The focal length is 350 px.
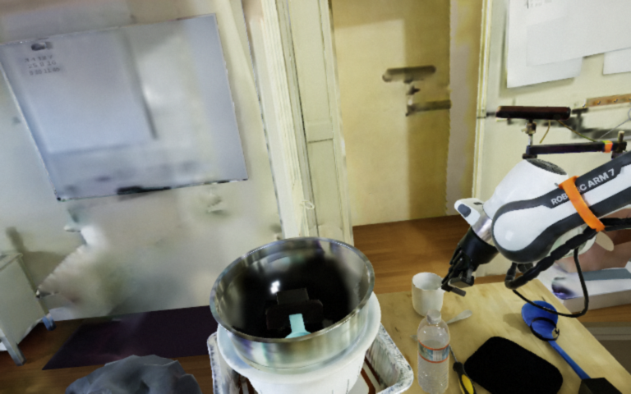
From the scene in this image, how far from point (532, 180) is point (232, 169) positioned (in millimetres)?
1812

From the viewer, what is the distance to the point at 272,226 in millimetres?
2348

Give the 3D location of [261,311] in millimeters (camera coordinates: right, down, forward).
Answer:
(-99, 212, 654)

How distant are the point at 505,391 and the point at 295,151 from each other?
0.874m

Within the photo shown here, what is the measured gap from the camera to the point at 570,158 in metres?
2.176

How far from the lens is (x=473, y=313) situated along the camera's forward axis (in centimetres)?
96.1

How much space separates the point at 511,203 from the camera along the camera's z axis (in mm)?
574

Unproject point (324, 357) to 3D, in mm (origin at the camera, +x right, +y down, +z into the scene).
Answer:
(13, 218, 479)

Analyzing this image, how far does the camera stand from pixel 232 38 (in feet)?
6.269

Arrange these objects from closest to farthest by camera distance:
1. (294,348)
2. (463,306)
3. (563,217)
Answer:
(294,348), (563,217), (463,306)

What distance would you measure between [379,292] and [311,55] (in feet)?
5.330

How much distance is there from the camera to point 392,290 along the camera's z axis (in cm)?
249.5

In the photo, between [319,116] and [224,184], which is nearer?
[319,116]

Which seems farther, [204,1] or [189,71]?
[189,71]

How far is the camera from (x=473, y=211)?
28.43 inches

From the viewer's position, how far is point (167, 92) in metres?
2.007

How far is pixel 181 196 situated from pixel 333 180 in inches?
38.44
